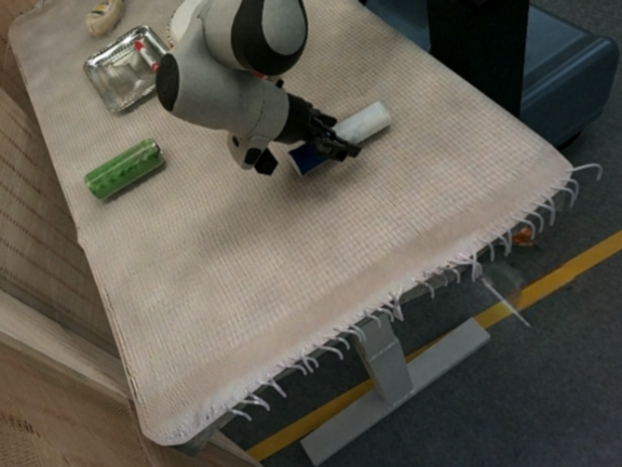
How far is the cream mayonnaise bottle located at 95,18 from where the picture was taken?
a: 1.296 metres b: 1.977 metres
a
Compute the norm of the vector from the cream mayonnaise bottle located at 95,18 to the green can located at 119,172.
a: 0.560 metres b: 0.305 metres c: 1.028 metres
a
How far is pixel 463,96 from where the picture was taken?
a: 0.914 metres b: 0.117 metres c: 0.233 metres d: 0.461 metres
a
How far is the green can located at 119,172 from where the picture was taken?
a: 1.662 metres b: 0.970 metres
b
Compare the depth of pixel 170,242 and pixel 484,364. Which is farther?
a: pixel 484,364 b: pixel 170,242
a
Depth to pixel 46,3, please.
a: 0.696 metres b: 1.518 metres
b
